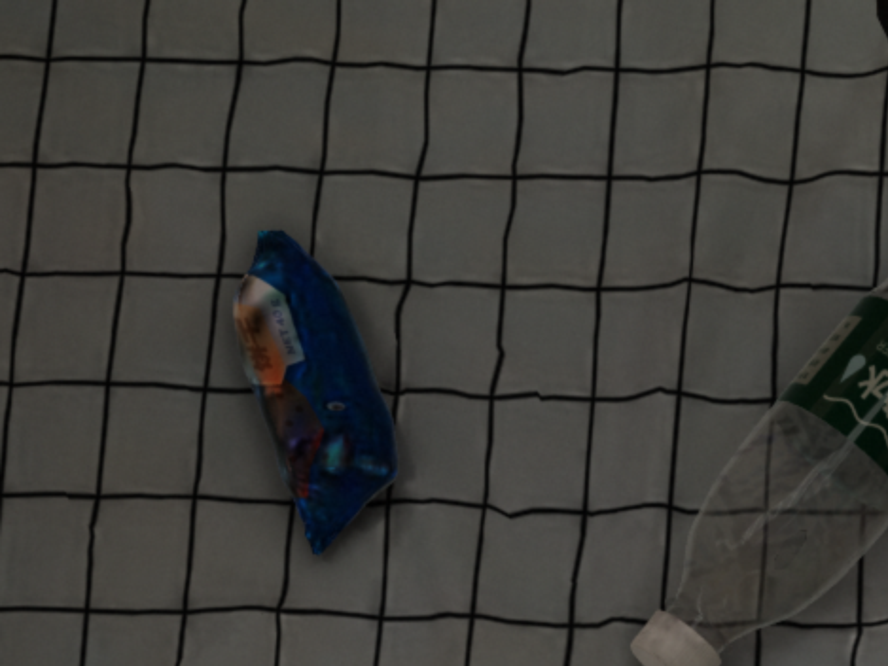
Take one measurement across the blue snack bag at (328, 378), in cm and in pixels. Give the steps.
Actual size ≈ 4.6 cm
Endpoints: (257, 403), (370, 364)
Apparent size = sqrt((370 - 257)^2 + (403 - 364)^2) = 120 px
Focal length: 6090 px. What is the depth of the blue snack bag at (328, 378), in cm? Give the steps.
Distance = focal length * actual size / apparent size = 6090 * 4.6 / 120 = 233.4 cm
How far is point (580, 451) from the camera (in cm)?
235.7
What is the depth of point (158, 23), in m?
2.435
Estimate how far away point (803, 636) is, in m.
2.321
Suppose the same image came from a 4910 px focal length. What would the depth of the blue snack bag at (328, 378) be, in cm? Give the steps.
Distance = focal length * actual size / apparent size = 4910 * 4.6 / 120 = 188.2 cm
